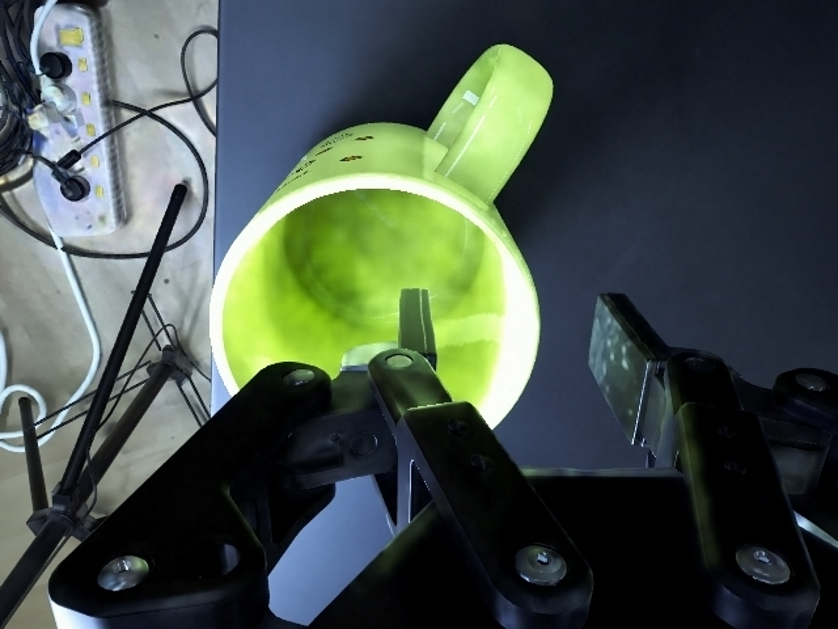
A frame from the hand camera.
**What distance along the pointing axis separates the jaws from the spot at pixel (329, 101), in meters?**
0.095

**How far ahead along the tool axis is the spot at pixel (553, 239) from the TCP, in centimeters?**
9.4

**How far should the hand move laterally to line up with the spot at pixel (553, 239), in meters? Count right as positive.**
+0.032

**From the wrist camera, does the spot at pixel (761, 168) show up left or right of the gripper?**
right

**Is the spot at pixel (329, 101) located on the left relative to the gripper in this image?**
Yes.

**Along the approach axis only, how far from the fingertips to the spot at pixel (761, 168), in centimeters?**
9.3

